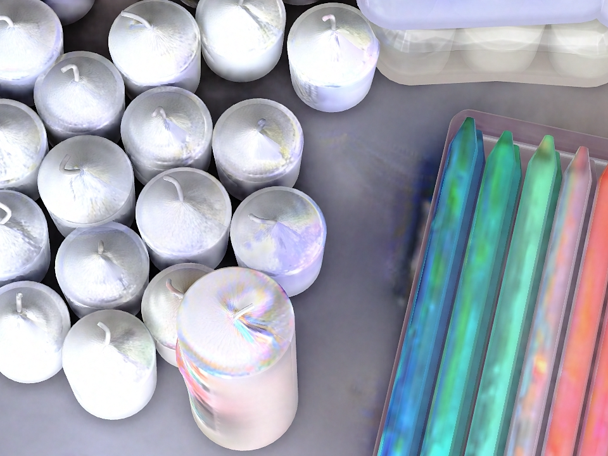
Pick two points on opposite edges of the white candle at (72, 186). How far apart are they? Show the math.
Real span ≈ 3.9 cm
Opposite edges: (39, 192), (134, 177)
Apparent span = sqrt((134 - 39)^2 + (192 - 177)^2) = 96 px
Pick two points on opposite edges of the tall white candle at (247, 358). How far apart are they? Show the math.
Real span ≈ 4.7 cm
Opposite edges: (176, 361), (296, 356)
Apparent span = sqrt((296 - 176)^2 + (361 - 356)^2) = 120 px
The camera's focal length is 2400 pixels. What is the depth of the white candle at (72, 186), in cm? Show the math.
Distance = focal length * real span / apparent span = 2400 * 3.9 / 96 = 97.5 cm
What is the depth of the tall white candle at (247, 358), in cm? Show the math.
Distance = focal length * real span / apparent span = 2400 * 4.7 / 120 = 94.0 cm
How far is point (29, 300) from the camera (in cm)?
96.2
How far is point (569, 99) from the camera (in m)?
1.03
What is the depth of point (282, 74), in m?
1.03
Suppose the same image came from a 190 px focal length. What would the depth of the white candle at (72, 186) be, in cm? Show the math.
Distance = focal length * real span / apparent span = 190 * 3.9 / 96 = 7.7 cm
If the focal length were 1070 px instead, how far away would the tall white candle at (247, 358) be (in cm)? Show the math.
Distance = focal length * real span / apparent span = 1070 * 4.7 / 120 = 41.9 cm
